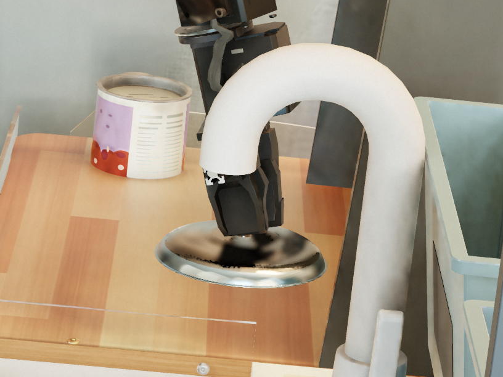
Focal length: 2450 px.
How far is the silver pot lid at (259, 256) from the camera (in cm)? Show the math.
Actual size ≈ 9.0 cm
Edge pixels: (156, 246), (327, 264)
Apparent size = √((327 - 156)² + (264 - 246)²) = 172 px
Distance from the camera = focal length × actual size / apparent size = 2450 × 9.0 / 172 = 128.2 cm
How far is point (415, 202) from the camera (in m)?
1.148
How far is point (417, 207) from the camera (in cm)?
115.1
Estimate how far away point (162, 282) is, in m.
1.446
